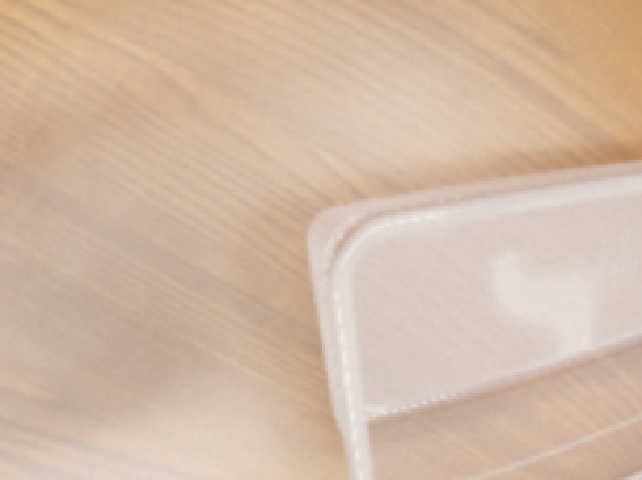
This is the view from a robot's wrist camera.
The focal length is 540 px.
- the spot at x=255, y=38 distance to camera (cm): 22.5
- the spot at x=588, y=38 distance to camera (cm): 26.1
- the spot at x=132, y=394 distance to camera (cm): 23.9
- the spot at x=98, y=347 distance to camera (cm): 23.2
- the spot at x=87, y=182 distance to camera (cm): 21.9
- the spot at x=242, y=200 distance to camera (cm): 23.6
